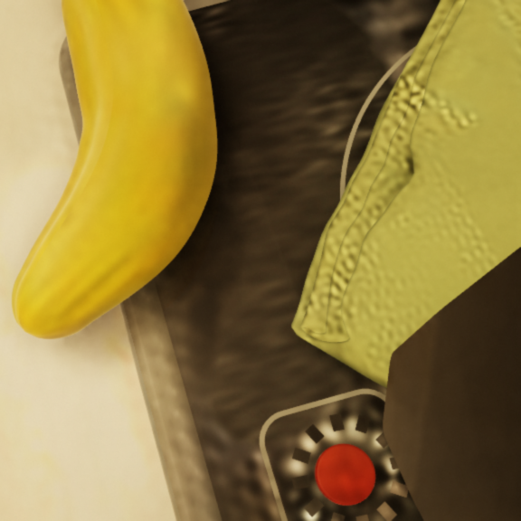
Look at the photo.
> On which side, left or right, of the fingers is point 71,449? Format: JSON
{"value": "left"}
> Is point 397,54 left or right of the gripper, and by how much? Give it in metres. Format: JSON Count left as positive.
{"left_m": -0.061}
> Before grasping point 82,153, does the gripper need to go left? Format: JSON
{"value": true}
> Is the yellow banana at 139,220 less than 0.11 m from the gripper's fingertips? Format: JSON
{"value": true}
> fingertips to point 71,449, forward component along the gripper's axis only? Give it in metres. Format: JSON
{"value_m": 0.048}
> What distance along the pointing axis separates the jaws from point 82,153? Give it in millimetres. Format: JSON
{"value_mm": 70}
